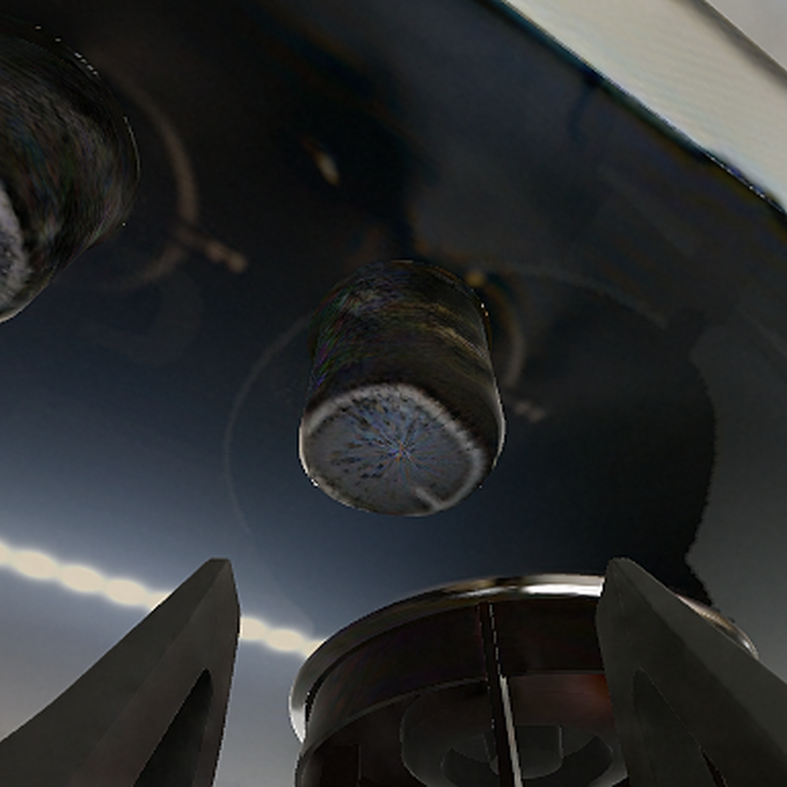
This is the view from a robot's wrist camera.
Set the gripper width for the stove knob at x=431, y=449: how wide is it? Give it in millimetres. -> About 41 millimetres.
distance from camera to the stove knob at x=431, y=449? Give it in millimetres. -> About 122 millimetres.
